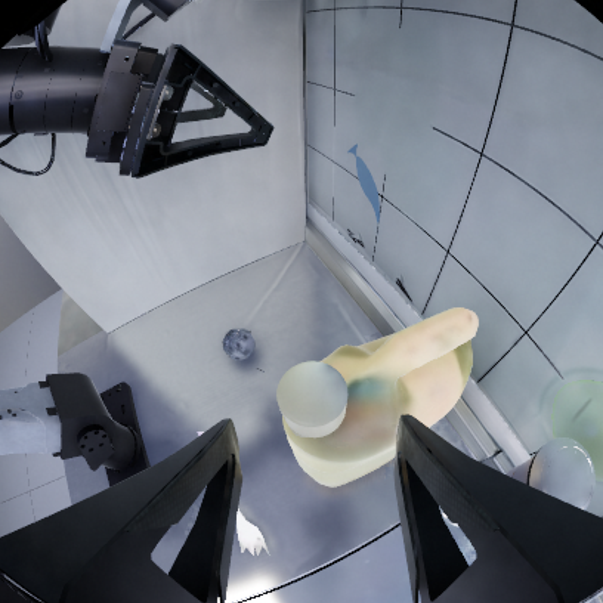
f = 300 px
**Question:** Which is closer: the white fork located at 247,537, the steel wool ball located at 235,337?
**Answer:** The nearer one is the white fork.

**Question:** Taking the point at 489,123 as the reference, how far behind it is the point at 260,231 in depth?
**Answer:** Close to 33.9 cm.

**Question:** At what distance from the camera does the point at 189,222 appear?
**Answer:** Its depth is about 40.5 cm.

**Question:** Along the viewing direction, how far away is the point at 110,157?
**Answer:** The depth is 12.7 cm.

**Question:** The point at 430,58 or the point at 212,217, farther from camera?
**Answer:** The point at 212,217 is more distant.

**Question:** Camera distance of the point at 427,84?
**Answer:** Maybe 17.7 cm.

